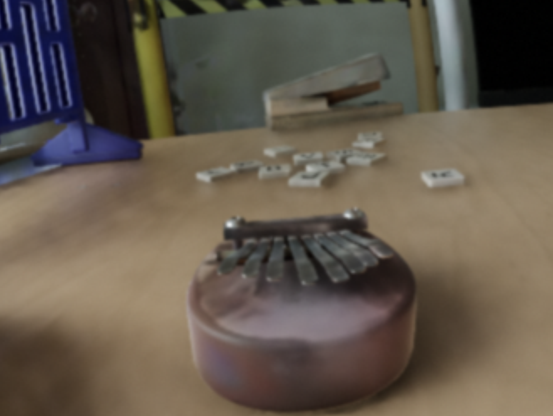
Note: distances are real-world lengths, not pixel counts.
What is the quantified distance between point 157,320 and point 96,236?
0.09 m

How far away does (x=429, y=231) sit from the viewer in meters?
0.18

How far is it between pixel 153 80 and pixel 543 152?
3.099 feet

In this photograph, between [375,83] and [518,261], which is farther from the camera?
[375,83]

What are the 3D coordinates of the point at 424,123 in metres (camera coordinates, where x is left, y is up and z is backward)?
(-0.132, 0.071, -0.415)

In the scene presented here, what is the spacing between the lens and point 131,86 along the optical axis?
1.54m

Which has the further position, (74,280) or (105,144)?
(105,144)

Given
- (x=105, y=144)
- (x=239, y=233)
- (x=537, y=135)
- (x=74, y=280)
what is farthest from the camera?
(x=105, y=144)

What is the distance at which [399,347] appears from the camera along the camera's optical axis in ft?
0.31

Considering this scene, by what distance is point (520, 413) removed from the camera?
3.25 inches

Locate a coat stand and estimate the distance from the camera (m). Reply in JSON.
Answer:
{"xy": [452, 63], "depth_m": 0.701}

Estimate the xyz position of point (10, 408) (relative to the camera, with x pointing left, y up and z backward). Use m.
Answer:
(0.057, -0.047, -0.092)

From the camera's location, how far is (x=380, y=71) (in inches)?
18.24

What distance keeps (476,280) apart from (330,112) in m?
0.34

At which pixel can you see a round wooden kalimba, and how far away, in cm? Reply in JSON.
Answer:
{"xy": [308, 336], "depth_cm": 8.7}

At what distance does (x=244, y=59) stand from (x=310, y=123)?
64.60 inches

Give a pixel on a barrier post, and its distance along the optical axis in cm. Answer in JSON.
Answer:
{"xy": [429, 103], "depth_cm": 136.5}

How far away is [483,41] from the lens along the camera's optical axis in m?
1.62

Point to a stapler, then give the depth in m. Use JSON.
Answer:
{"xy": [345, 81], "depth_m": 0.460}

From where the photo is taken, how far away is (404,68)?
1.96m

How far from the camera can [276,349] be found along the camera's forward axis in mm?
86
